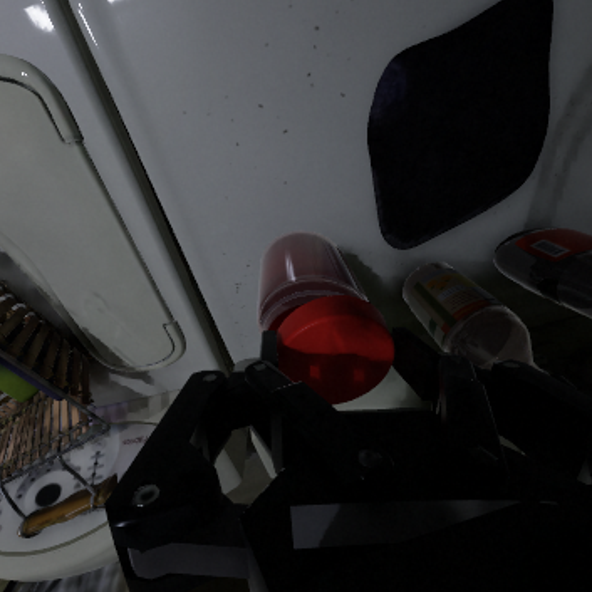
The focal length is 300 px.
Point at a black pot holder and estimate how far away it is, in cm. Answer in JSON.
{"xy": [426, 103], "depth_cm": 27.4}
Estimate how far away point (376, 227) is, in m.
0.338
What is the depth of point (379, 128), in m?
0.285
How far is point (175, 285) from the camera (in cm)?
34.9
